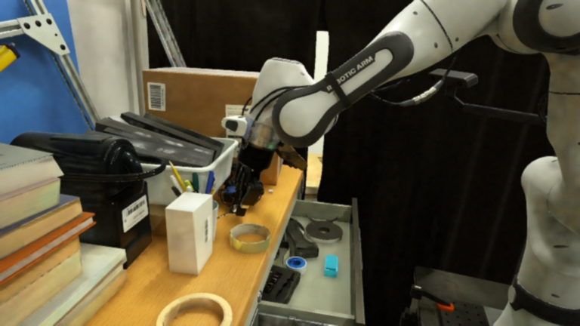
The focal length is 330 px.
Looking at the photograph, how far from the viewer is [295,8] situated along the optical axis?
1251 millimetres

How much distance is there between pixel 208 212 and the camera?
0.60 meters

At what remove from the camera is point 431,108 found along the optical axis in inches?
49.09

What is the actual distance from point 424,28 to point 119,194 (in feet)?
1.87

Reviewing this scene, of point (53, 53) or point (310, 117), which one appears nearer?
point (310, 117)

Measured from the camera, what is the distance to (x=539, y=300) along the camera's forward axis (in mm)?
614

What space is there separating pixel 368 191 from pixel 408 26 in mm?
964

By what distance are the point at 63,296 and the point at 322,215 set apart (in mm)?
808

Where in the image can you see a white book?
(94, 259)

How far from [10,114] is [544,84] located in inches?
68.84

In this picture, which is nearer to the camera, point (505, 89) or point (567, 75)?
point (567, 75)

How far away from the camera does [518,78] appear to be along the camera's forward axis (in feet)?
3.90

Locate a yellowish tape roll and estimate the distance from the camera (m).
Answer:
(266, 233), 0.700 m

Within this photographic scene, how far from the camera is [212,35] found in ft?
4.29

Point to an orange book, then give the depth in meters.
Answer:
(84, 222), 0.463 meters

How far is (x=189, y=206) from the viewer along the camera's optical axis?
559 mm

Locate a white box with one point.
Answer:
(191,238)

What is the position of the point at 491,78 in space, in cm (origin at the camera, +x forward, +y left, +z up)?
(118.7, -72.3, 30.2)

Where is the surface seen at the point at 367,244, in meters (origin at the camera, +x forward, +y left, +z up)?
(1.540, -0.360, -0.381)

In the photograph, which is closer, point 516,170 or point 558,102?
point 558,102

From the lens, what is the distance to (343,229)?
1081 millimetres
